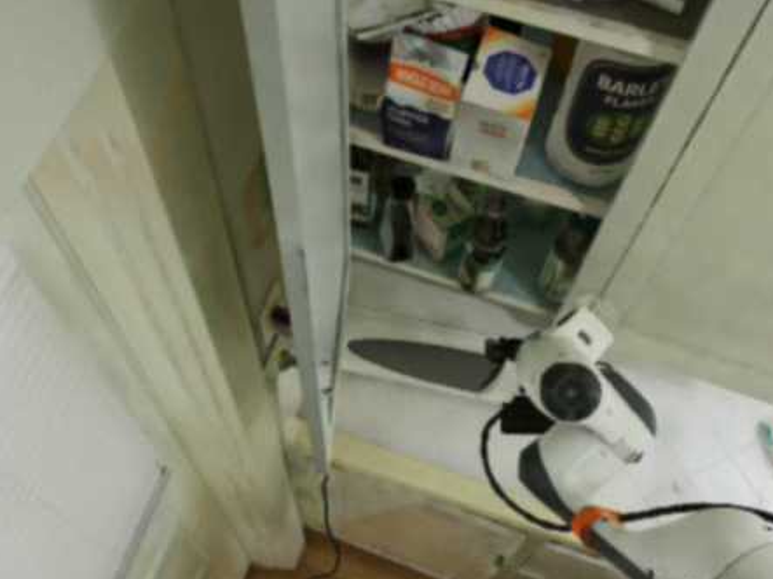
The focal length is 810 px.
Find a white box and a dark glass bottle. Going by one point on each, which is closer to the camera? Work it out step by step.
White box: pixel (506, 84), depth ~ 105.2 cm
Dark glass bottle: pixel (485, 225), depth ~ 123.7 cm
Compare the depths: 105.2 < 123.7
Answer: white box
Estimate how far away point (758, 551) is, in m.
0.758
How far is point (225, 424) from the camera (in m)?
1.295
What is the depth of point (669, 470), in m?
1.665
